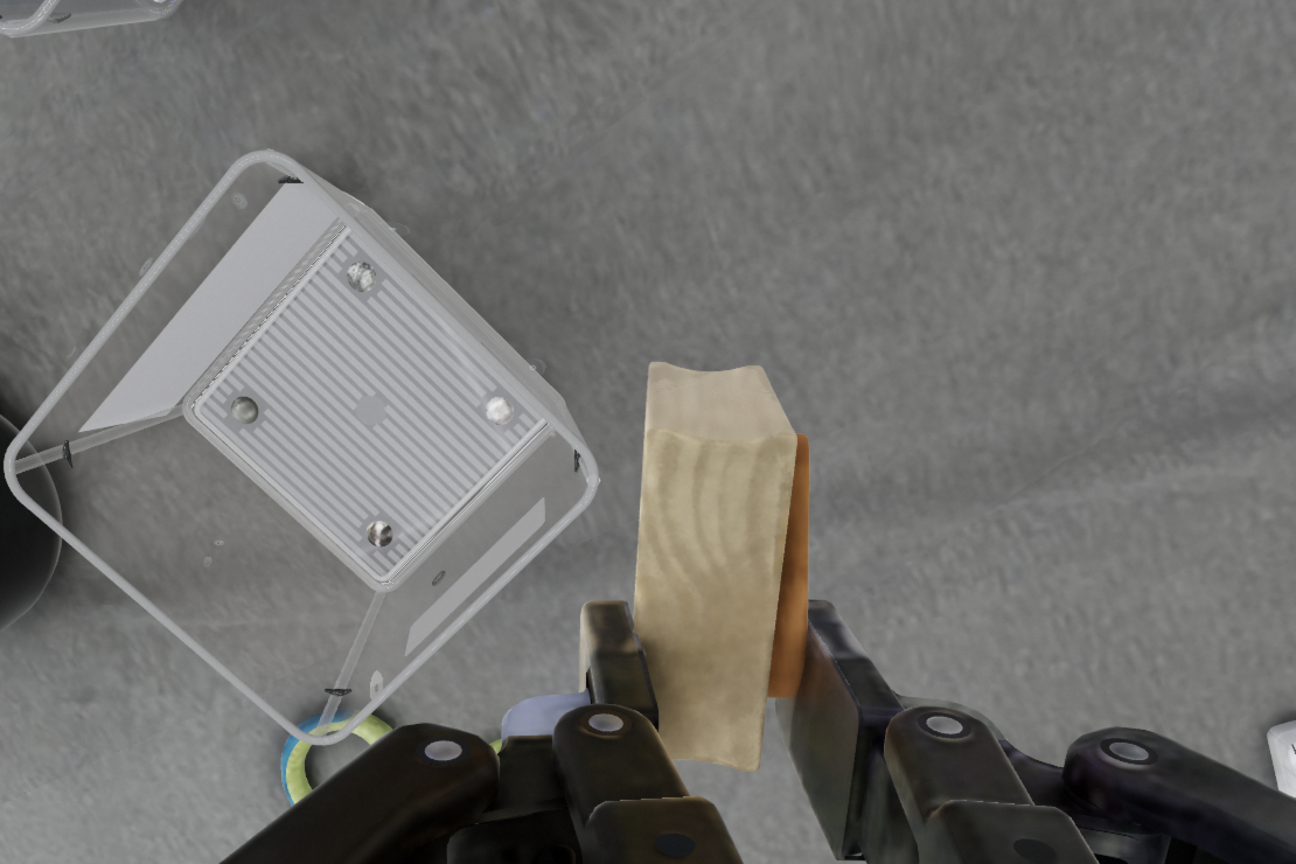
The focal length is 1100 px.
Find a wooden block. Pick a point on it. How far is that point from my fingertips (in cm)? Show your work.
Where the fingertips would meet: pixel (705, 659), depth: about 17.2 cm
Wooden block: pixel (701, 439), depth: about 14.4 cm
Forward = object depth - fingertip depth = 14.4 - 17.2 = -2.8 cm
Right of the fingertips: about -0.5 cm
Down from the fingertips: about -3.1 cm
Distance = sqrt(forward^2 + right^2 + down^2) = sqrt((-2.8)^2 + (-0.5)^2 + (-3.1)^2) = 4.2 cm
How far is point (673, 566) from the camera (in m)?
0.150
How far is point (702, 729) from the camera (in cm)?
15.8
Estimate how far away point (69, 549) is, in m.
0.335
